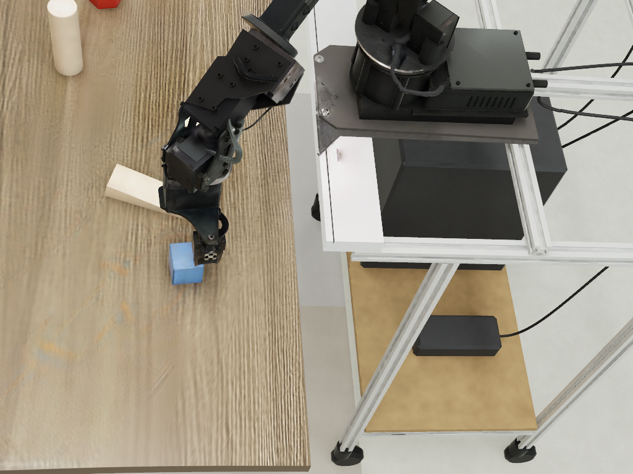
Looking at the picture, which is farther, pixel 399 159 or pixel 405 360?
pixel 405 360

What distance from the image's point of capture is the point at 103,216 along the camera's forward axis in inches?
37.32

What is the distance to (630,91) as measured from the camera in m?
1.191

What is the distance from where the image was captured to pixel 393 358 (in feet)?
4.075

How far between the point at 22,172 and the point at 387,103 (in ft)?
1.270

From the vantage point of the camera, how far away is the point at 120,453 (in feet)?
2.716

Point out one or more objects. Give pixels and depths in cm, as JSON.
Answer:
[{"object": "tall natural wood cylinder", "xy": [57, 12], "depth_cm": 95.9}]

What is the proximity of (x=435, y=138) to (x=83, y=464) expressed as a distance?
51.3 cm

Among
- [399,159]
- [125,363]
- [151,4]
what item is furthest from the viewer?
[399,159]

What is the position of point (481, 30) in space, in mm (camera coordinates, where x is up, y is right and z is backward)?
(230, 184, -1076)

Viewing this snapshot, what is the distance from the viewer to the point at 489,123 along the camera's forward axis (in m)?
1.087

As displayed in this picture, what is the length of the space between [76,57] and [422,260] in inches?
16.65

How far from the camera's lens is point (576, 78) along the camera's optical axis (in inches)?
46.69

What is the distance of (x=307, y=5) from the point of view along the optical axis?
2.428 ft

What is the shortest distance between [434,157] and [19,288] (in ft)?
2.207

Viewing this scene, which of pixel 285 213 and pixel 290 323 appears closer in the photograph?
pixel 290 323

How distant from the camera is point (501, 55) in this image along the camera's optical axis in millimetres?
1061

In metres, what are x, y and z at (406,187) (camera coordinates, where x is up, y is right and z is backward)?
(0.072, 0.131, -1.411)
